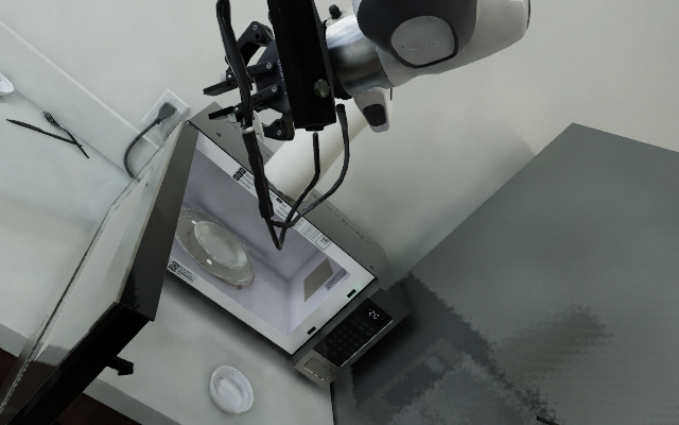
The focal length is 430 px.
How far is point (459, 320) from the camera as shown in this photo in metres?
0.894

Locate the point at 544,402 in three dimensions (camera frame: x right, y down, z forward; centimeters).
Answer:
(30.9, 28.5, 64.3)

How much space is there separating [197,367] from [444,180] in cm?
80.4

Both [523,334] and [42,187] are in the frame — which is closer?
[523,334]

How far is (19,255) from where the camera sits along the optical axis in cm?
67.2

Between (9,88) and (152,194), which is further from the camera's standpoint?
(9,88)

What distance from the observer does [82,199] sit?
891 mm

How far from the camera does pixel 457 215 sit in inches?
49.88

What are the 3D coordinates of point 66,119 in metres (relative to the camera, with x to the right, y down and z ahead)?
(-0.668, -0.227, 1.044)

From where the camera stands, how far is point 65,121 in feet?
3.431

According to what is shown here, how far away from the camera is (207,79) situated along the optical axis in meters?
1.062

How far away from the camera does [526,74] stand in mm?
1138

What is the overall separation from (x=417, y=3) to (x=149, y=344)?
69.0 cm

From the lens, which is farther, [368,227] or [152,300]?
[368,227]

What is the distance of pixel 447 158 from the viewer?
1.200 meters

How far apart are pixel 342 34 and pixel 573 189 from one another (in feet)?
2.318

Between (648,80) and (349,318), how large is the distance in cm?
104.9

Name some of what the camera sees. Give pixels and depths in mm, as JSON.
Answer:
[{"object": "white plastic lid", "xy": [230, 394], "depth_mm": 787}]
